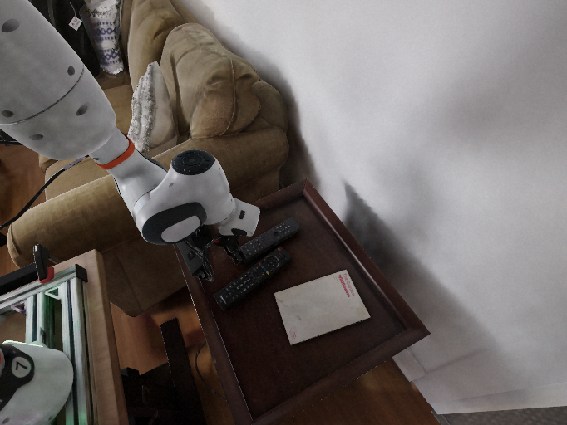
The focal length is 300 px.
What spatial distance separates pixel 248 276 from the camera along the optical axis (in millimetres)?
719

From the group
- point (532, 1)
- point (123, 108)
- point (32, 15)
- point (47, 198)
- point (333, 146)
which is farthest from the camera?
point (123, 108)

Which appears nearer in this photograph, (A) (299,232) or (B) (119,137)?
(B) (119,137)

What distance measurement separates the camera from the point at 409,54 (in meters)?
0.517

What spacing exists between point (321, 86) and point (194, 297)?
632 millimetres

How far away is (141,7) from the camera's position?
1.378 meters

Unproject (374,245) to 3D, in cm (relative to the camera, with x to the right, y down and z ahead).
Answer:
(28.1, 10.3, 93.2)

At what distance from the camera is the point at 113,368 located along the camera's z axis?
59.0 centimetres

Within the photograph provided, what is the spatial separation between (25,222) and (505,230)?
1.148 m

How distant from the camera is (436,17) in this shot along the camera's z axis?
1.474ft

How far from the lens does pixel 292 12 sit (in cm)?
77.2

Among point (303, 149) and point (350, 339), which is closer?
point (350, 339)

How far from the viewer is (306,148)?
3.514 feet

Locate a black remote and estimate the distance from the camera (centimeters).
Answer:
[268,266], 73.0 centimeters

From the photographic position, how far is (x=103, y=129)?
0.333 meters

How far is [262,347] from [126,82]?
1.676 metres

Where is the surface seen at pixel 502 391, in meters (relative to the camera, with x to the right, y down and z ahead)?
(0.500, 0.411, 0.690)

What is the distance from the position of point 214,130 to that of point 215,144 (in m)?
0.043

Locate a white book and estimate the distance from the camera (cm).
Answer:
(318, 316), 66.7 cm
